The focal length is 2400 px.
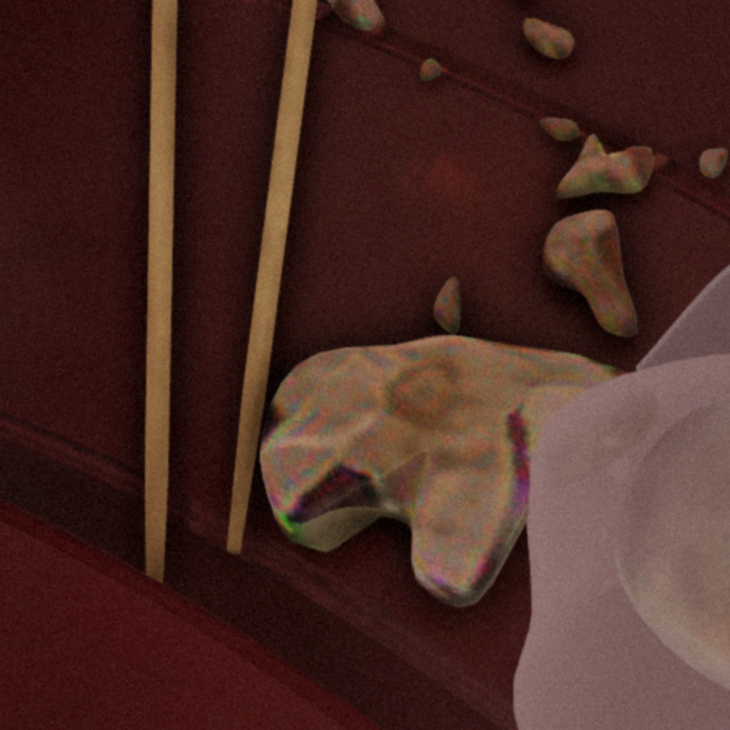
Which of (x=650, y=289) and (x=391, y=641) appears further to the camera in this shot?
(x=650, y=289)

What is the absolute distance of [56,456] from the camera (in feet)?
2.074

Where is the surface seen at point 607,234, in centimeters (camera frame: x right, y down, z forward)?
(6.5, -3.5, 64.0)

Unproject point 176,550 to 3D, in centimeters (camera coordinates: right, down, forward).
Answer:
(-4.8, 4.8, 61.7)

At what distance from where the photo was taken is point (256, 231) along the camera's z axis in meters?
0.662

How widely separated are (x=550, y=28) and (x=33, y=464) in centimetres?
19.1

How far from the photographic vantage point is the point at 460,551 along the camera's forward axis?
0.587m

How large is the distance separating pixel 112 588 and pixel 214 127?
160 millimetres

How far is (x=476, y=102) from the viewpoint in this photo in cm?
67.9

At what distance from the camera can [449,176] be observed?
668 mm

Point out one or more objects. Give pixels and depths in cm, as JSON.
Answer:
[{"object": "jagged food scrap", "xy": [602, 174], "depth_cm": 65.7}, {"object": "curved food scrap", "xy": [366, 13], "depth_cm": 69.0}, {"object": "crumpled beige napkin", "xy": [431, 405], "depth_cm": 61.4}]

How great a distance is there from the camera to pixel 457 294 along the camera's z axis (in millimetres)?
644

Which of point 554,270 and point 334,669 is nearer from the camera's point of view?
point 334,669

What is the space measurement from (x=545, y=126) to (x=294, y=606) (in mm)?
158

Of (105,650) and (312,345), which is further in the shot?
(312,345)

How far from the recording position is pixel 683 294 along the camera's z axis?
0.647 metres

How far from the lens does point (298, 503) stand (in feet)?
1.934

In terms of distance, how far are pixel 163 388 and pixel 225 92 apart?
0.329ft
